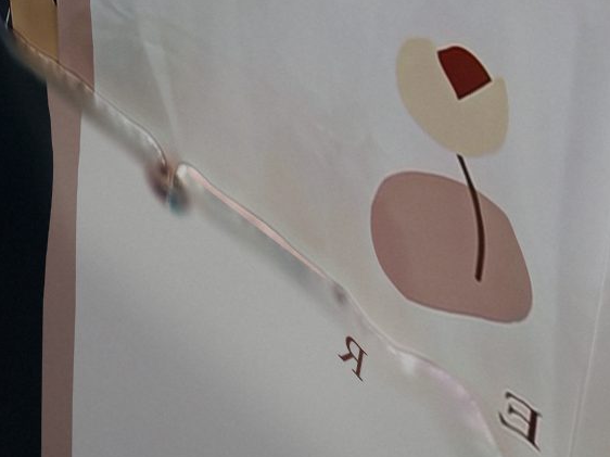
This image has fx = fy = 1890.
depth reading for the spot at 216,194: 4.8 feet.
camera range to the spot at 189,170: 4.9 feet.
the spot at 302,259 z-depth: 4.6 feet.
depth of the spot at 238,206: 4.8 feet.
